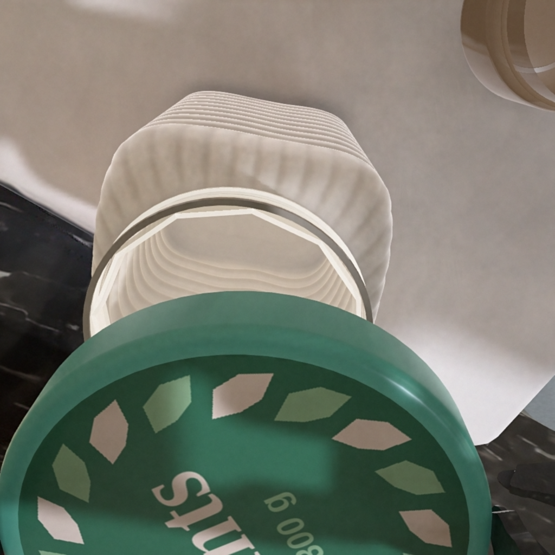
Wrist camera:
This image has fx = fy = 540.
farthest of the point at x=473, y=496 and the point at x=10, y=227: the point at x=10, y=227
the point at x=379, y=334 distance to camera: 90 millimeters
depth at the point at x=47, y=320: 900 millimeters
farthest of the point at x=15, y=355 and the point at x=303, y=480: the point at x=15, y=355
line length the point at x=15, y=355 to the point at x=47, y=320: 92 millimeters
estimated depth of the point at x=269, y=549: 96 millimeters
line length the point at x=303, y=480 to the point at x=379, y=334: 27 millimeters
